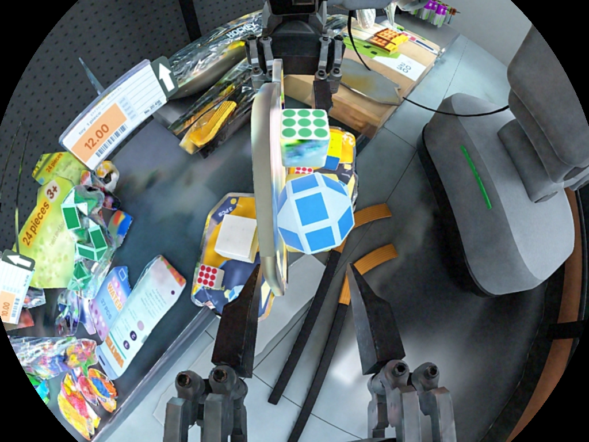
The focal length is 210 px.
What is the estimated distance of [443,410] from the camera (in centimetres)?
3.5

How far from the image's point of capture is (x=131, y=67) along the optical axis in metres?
0.304

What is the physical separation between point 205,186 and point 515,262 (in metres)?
0.644

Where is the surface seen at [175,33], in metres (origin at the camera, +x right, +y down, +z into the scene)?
(-0.299, -0.471, 0.325)

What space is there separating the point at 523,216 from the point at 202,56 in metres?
0.744

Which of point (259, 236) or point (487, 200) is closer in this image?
point (259, 236)

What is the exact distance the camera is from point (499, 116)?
358mm

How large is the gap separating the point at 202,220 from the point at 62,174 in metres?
0.287

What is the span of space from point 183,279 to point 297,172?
25.8 centimetres

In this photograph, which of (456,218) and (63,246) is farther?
(456,218)

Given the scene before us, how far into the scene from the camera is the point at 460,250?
408mm

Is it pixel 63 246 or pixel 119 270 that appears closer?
pixel 63 246

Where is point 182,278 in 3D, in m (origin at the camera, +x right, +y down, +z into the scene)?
(-0.180, 0.092, 0.300)

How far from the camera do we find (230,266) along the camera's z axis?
32.7cm

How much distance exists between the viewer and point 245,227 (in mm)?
302

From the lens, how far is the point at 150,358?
26.3cm

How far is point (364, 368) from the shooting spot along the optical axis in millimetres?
72
